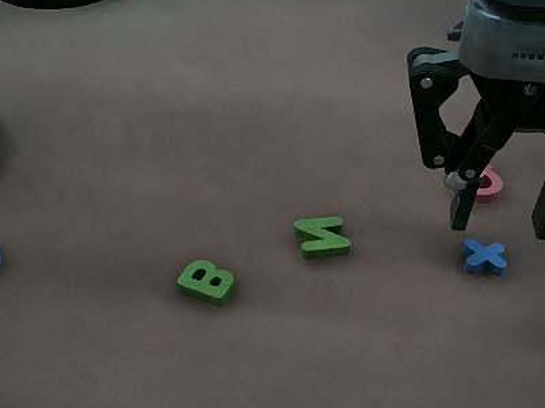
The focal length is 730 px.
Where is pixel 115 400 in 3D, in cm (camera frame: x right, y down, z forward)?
(-8.1, 10.2, 37.5)

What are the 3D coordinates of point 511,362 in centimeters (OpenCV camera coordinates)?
(13.2, 8.7, 40.2)

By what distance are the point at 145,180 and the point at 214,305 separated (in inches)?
5.18

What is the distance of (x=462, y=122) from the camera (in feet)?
1.931

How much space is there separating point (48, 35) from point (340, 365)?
1.486 feet

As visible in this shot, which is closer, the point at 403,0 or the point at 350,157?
the point at 350,157

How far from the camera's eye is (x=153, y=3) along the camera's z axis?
0.746 meters

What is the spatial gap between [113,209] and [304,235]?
131mm

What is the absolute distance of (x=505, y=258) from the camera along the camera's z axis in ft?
1.532

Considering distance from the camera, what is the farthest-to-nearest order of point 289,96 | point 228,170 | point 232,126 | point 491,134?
point 289,96
point 232,126
point 228,170
point 491,134

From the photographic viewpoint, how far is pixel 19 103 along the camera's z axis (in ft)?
1.946

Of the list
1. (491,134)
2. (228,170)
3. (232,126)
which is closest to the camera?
(491,134)

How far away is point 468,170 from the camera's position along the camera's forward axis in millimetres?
387

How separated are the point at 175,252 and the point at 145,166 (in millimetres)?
97

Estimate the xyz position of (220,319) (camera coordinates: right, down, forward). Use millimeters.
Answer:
(-30, 67, 420)

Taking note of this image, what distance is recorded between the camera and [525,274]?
0.456 metres

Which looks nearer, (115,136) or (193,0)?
(115,136)

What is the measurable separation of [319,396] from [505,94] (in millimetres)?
179

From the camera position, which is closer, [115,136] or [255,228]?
[255,228]

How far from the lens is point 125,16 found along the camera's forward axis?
721 millimetres

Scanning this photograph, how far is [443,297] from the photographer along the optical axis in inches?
17.27

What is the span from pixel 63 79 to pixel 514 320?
0.415 meters

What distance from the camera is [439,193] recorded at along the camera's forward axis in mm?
517
